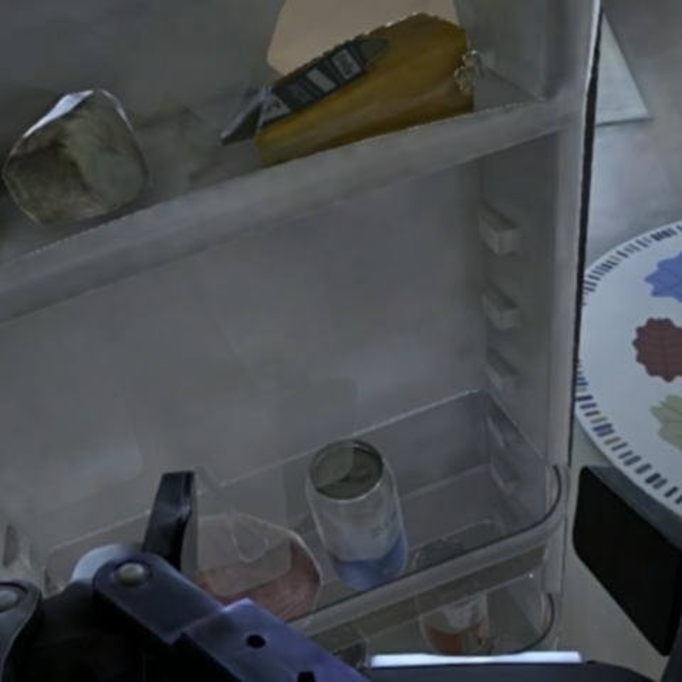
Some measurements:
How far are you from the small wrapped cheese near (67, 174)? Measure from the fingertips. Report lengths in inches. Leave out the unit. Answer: 7.4
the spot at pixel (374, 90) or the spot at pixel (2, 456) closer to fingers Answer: spot at pixel (374, 90)
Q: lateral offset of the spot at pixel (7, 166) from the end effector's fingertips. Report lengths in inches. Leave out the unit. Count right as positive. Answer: -5.0
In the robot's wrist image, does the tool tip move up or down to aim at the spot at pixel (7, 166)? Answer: up
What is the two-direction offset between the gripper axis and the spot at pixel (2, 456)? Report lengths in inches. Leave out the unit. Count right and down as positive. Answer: -7.7, 4.7
